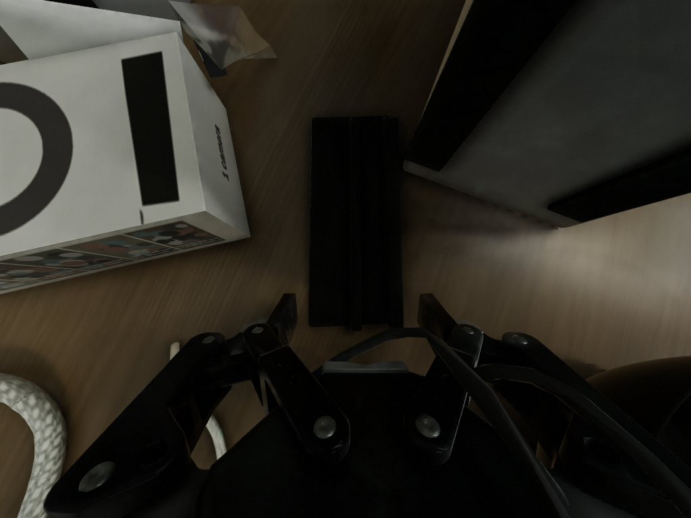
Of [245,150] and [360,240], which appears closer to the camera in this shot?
[360,240]

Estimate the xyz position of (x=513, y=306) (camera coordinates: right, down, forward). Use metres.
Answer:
(0.123, 0.035, 0.169)

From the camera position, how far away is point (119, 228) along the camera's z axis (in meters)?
0.116

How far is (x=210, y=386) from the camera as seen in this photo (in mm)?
96

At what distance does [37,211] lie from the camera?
11.7cm

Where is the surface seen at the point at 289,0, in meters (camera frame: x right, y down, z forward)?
(-0.050, -0.230, 0.205)

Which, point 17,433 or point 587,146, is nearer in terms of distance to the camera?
point 587,146

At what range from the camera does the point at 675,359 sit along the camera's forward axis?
0.368ft

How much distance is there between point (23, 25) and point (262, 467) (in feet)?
0.771

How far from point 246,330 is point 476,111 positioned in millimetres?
144

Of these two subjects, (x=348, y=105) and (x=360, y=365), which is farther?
(x=348, y=105)

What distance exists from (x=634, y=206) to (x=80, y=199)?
29.3 cm

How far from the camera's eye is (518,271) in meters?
0.172

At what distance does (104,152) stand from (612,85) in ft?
0.744

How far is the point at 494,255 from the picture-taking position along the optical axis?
6.85 inches

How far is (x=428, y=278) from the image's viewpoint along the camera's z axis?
0.562 feet

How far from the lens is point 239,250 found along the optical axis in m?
0.174
